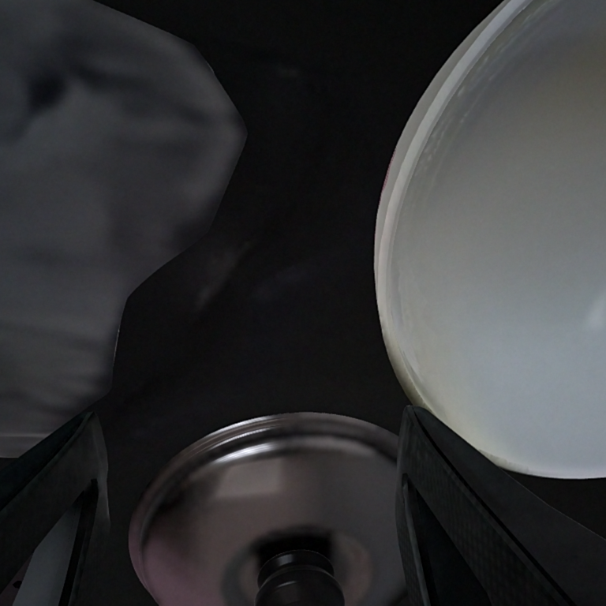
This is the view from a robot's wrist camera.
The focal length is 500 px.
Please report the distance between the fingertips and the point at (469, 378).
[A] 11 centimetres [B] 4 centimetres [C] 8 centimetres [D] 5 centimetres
A

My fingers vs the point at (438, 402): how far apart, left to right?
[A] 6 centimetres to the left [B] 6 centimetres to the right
B

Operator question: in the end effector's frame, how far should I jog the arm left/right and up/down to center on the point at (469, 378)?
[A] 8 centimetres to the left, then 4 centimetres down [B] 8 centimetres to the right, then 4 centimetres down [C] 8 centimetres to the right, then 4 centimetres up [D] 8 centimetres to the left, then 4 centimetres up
B

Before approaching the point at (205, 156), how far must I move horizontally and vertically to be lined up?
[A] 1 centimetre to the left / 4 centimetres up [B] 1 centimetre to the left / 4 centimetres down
A

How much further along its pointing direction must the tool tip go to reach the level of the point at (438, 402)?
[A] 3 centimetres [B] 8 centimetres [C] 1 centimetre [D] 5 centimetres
D

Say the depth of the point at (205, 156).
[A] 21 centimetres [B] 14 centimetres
B

